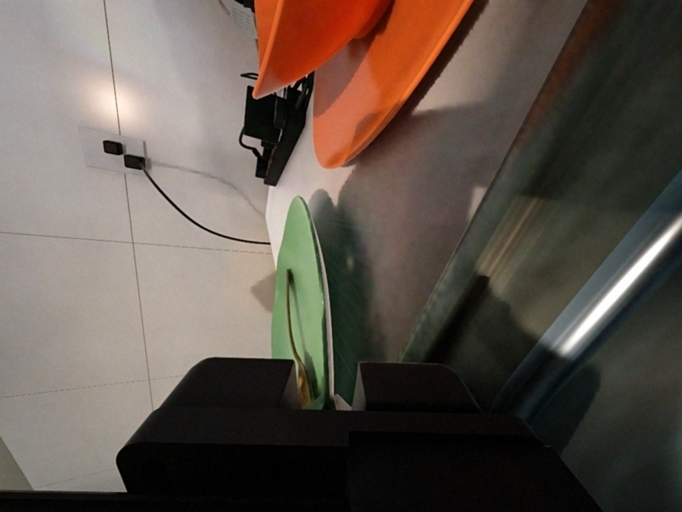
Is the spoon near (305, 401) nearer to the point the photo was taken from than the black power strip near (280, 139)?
yep
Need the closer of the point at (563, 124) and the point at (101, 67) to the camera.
the point at (563, 124)
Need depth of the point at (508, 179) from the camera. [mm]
72 mm
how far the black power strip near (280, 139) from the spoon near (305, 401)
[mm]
370 mm
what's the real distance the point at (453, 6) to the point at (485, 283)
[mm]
98 mm
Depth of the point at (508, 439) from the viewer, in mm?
32 mm
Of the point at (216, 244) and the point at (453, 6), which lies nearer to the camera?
the point at (453, 6)
